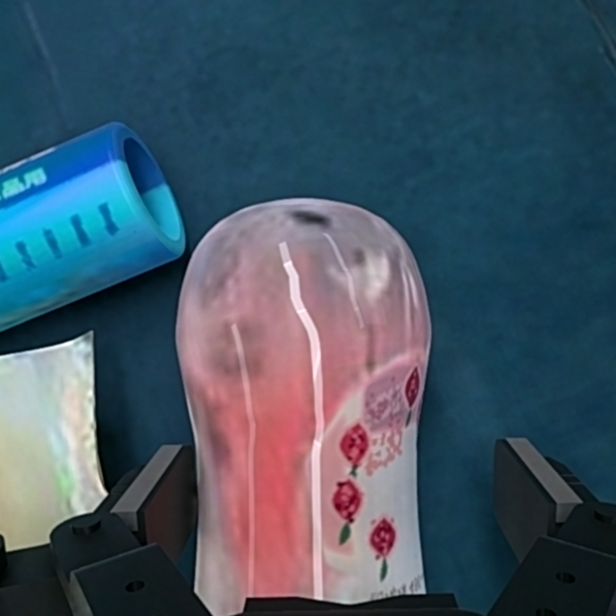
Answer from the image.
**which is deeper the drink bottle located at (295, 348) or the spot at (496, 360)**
The spot at (496, 360)

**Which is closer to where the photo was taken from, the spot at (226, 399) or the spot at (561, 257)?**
The spot at (226, 399)

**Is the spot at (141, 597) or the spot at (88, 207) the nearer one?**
The spot at (141, 597)

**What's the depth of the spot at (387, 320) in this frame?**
About 13.2cm

